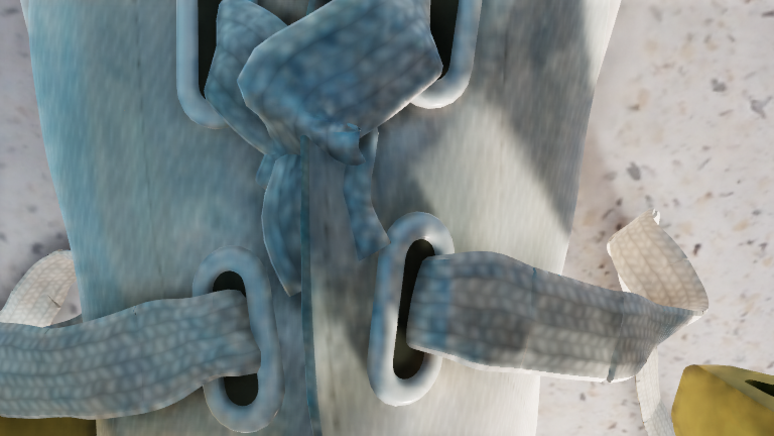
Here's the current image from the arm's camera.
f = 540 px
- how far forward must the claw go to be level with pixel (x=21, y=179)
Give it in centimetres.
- 5.1 cm
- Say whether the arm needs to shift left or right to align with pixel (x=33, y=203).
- left
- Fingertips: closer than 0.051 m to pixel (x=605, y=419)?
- no
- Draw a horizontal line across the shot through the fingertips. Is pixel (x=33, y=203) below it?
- no
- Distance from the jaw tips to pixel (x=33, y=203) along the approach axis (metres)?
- 0.050 m
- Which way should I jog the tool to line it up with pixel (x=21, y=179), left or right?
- left
